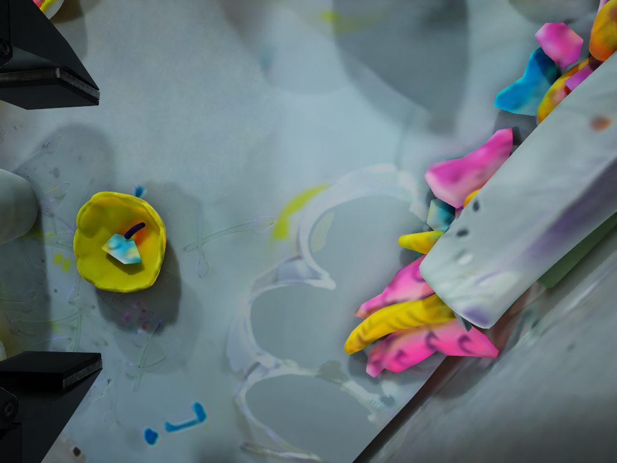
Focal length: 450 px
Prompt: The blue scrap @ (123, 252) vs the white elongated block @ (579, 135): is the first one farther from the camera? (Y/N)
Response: Y

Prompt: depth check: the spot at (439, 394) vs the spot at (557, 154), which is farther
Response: the spot at (439, 394)

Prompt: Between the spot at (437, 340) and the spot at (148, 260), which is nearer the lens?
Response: the spot at (437, 340)

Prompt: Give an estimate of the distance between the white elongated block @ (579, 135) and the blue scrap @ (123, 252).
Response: 23.9 cm

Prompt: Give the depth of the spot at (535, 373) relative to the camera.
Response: 17.0 cm

